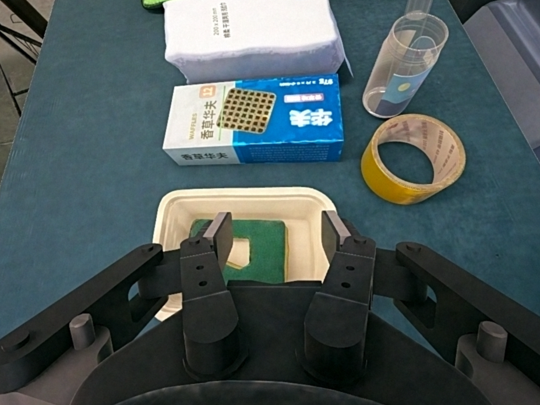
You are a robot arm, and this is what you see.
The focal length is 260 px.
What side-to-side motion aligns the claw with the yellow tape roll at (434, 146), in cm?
18.2 centimeters to the right.

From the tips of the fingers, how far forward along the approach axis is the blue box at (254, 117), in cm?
17.2 centimeters.

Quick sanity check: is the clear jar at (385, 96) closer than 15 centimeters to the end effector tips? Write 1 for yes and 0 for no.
0

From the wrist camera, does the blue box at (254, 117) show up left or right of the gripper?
Left.

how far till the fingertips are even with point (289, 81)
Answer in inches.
7.8 inches.

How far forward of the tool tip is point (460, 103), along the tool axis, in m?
0.229 meters.

